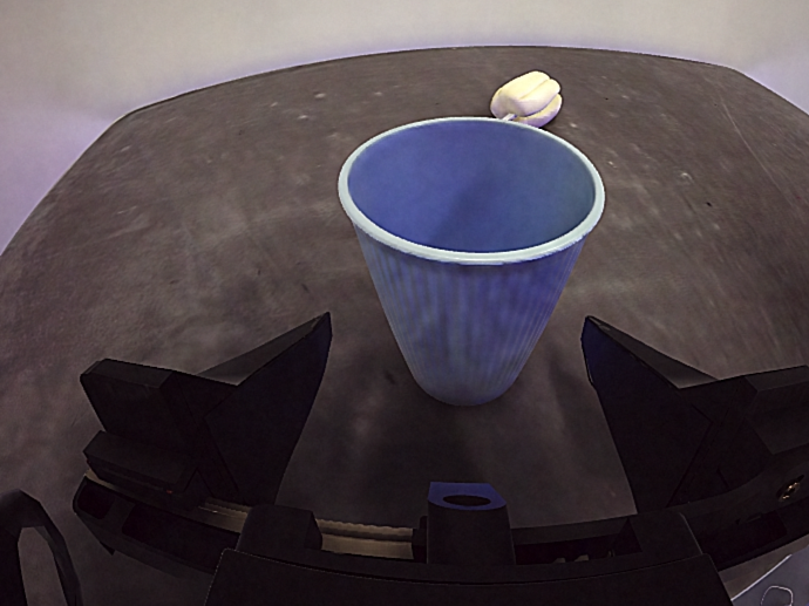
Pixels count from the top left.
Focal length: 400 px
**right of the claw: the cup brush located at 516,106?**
yes

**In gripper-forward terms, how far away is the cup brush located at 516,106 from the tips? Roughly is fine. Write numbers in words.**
twenty-six centimetres

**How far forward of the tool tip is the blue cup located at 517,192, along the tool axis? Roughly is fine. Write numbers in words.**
four centimetres

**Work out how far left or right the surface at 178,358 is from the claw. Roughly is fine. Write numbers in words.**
left by sixteen centimetres

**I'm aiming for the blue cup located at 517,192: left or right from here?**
right

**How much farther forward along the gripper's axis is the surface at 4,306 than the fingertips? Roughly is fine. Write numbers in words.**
six centimetres

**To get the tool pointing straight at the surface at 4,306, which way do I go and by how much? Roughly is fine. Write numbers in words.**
left by forty-three centimetres, then down by four centimetres

